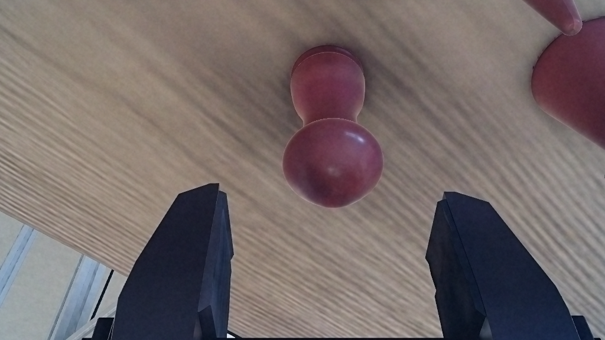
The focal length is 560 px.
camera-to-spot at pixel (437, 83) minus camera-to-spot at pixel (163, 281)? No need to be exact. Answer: About 3 inches.
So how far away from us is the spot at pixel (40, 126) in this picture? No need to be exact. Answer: About 8 inches.
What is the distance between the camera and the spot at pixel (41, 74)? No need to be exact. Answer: About 8 inches.
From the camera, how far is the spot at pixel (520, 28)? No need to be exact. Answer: About 7 inches.
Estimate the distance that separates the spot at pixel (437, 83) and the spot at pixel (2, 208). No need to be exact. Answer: About 7 inches.
